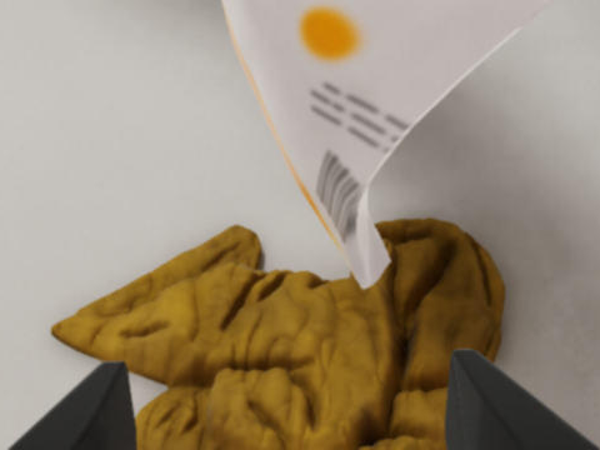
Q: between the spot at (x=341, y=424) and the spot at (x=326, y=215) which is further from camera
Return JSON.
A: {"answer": "spot at (x=341, y=424)"}
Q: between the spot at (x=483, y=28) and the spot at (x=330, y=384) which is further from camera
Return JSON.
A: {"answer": "spot at (x=330, y=384)"}
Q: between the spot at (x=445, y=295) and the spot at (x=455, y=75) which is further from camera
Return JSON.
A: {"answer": "spot at (x=445, y=295)"}
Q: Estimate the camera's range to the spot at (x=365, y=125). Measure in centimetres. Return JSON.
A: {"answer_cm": 16}
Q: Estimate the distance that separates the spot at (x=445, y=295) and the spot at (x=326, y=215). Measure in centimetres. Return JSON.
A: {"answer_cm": 15}
